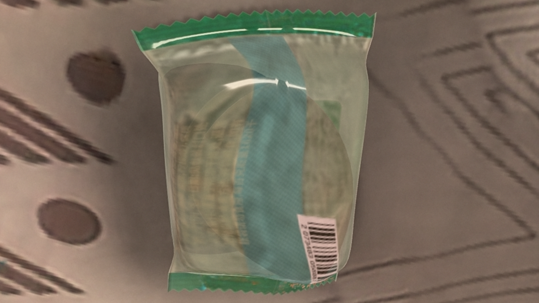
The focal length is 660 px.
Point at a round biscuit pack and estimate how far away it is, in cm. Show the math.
Pixel: (295, 118)
Opposite edges: (163, 149), (361, 154)
Span in pixels = sqrt((361 - 163)^2 + (154 - 149)^2) = 198 px
Actual span: about 4.7 cm
Depth = focal length * actual span / span in pixels = 660 * 4.7 / 198 = 15.7 cm
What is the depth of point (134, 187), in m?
0.175
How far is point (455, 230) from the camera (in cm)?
18.7
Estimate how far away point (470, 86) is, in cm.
17.1
